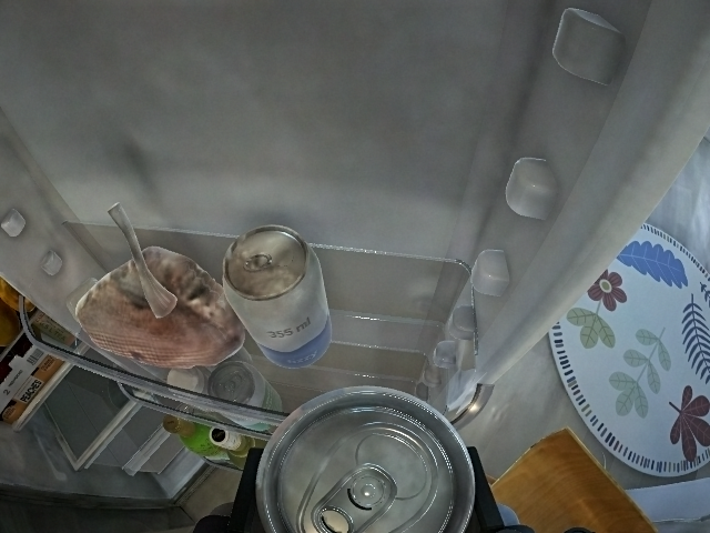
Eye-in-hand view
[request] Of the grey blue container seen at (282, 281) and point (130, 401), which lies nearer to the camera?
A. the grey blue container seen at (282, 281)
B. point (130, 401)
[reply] A
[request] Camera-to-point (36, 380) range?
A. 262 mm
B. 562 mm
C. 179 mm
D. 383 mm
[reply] B
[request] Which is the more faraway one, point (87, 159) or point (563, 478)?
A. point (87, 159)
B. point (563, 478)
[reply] B
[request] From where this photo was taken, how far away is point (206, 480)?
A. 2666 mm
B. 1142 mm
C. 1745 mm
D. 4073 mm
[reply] B
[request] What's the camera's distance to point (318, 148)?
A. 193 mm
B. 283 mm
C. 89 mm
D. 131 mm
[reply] A
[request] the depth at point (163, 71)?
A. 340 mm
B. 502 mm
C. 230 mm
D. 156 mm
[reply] D
